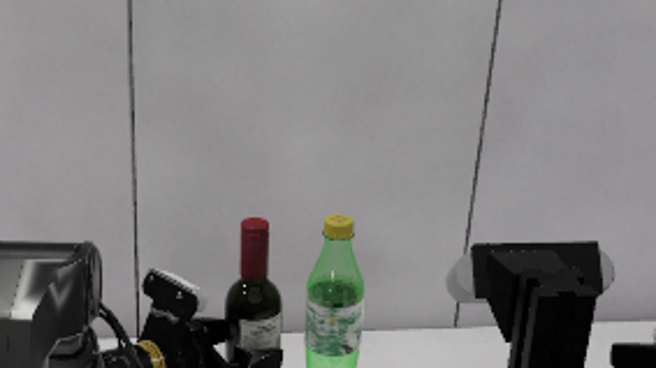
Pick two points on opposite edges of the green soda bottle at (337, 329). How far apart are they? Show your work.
Physical span ~ 6.1 cm
Endpoints: (304, 328), (361, 331)
Span in the image = sqrt((361 - 304)**2 + (331 - 328)**2) = 57 px
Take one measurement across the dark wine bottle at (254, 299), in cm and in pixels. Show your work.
Physical span ~ 6.1 cm
Endpoints: (224, 299), (282, 299)
Span in the image = 282 - 224 = 58 px
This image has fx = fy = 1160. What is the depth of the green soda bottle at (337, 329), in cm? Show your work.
Distance = focal length * physical span / span in the image = 1160 * 6.1 / 57 = 124.1 cm
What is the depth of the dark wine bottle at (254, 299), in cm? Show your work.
Distance = focal length * physical span / span in the image = 1160 * 6.1 / 58 = 122.0 cm
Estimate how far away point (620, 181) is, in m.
1.397
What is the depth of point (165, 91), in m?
1.297
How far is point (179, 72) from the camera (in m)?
1.288
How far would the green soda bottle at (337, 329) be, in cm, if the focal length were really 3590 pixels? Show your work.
Distance = focal length * physical span / span in the image = 3590 * 6.1 / 57 = 384.2 cm
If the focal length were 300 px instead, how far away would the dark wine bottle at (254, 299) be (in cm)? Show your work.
Distance = focal length * physical span / span in the image = 300 * 6.1 / 58 = 31.6 cm
